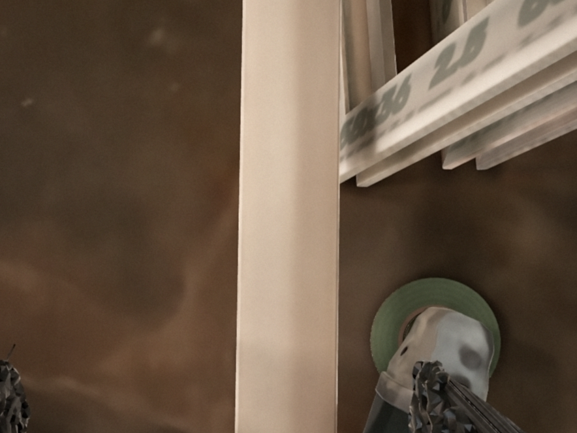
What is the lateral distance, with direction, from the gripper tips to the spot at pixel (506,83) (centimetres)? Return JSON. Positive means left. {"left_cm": -14.0}
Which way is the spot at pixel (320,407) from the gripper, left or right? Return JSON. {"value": "right"}
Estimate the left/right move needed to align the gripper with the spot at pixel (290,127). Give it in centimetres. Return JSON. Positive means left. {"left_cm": -1.3}
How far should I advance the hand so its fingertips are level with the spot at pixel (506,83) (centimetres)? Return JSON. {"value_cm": 25.9}
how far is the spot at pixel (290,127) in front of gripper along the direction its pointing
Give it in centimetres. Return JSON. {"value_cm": 3.4}
